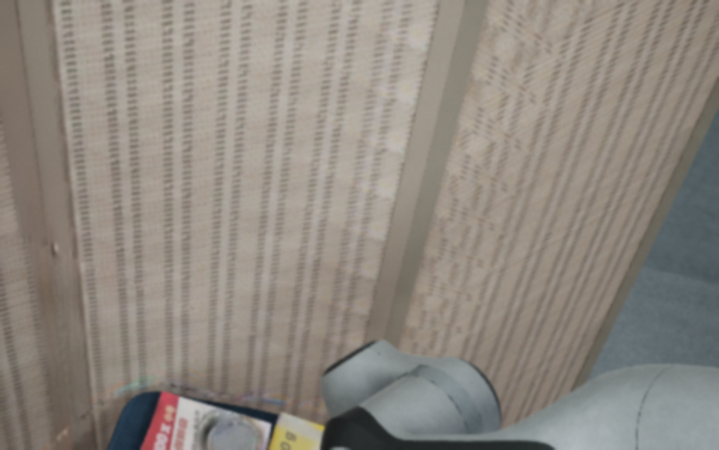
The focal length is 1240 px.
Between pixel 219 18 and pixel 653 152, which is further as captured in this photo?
pixel 653 152

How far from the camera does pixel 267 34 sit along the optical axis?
3.958ft

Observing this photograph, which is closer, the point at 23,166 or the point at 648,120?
the point at 23,166

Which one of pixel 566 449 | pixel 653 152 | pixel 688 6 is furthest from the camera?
pixel 653 152

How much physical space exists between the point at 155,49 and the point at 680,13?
0.620 metres

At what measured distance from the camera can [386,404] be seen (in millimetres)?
1066

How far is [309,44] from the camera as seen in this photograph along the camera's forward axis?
4.011 feet

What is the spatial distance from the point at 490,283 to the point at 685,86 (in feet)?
1.202

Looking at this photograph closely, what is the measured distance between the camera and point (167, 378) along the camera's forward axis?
5.441 ft

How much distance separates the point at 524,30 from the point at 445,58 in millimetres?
99

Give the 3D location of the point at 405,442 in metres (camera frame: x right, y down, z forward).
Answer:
(0.037, 0.177, 1.011)

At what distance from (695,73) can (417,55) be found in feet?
1.573

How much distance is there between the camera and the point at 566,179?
1583 mm

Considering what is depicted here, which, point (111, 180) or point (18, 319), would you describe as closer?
point (111, 180)

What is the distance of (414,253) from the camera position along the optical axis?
1.509 metres

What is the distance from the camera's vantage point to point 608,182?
165.3cm

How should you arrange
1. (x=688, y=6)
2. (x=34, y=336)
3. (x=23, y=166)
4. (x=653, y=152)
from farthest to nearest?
(x=653, y=152)
(x=34, y=336)
(x=688, y=6)
(x=23, y=166)

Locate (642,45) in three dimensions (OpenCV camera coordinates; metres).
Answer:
(0.330, -0.209, 1.441)

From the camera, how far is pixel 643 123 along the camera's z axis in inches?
62.32

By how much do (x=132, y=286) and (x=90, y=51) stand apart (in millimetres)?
382

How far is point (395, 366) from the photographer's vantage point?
1.138 meters

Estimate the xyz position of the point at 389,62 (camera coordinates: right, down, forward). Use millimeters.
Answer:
(31, -165, 1254)

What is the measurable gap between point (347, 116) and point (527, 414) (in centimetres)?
98.8
